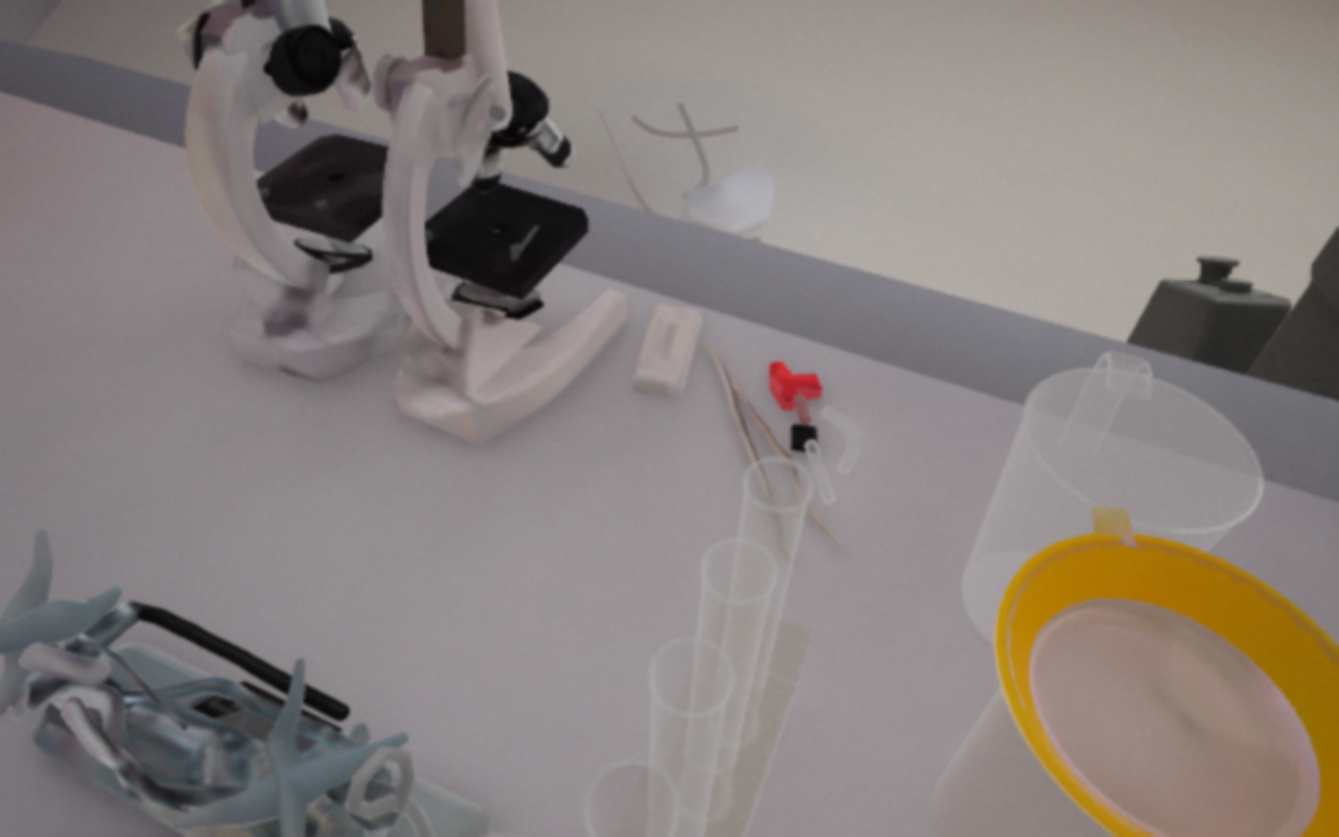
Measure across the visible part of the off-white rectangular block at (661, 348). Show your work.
Real span ~ 3.5 cm
Edges: (642, 343), (692, 357)
Apparent span = sqrt((692 - 642)**2 + (357 - 343)**2) = 52 px
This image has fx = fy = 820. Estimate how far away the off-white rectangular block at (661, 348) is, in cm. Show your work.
Distance = focal length * real span / apparent span = 820 * 3.5 / 52 = 55.2 cm
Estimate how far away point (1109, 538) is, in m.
0.286
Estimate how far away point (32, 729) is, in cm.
35.8
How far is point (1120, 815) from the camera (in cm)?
23.4
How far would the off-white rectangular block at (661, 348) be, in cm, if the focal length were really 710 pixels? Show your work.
Distance = focal length * real span / apparent span = 710 * 3.5 / 52 = 47.8 cm
